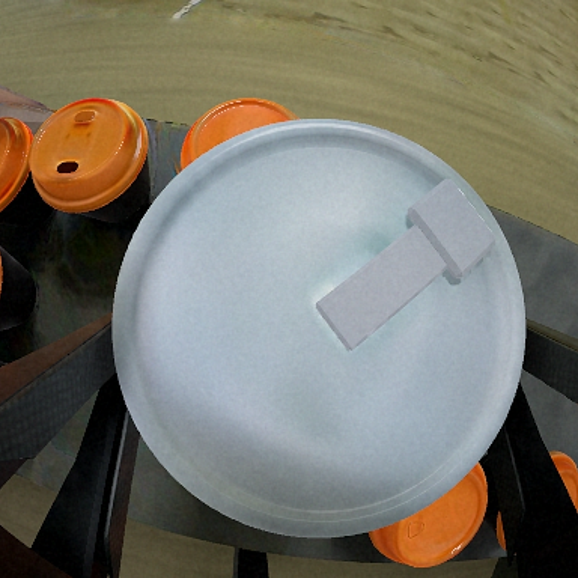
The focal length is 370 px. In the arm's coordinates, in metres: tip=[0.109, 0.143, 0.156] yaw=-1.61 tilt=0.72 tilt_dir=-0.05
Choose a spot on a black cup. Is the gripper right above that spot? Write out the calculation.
Black cup: pixel (12, 292)
Going straight down, the gripper lands at: (278, 338)
Offset right in the image ≈ -0.195 m
Offset up in the image ≈ 0.029 m
Image right, in the arm's axes = (cos(yaw), sin(yaw)) = (cos(-1.61), sin(-1.61)) = (-0.039, -0.999)
Image up, in the arm's axes = (-sin(yaw), cos(yaw)) = (0.999, -0.039)
Move = offset right × image right + offset up × image up = -0.195 × (-0.039, -0.999) + 0.029 × (0.999, -0.039) = (0.037, 0.194) m
New position = tip + move = (0.109, 0.143) + (0.037, 0.194) = (0.146, 0.337) m
Length of the move = √(0.037² + 0.194²) = 0.197 m
Lined up (within 0.02 m)? 0.197 ≥ 0.02, so no
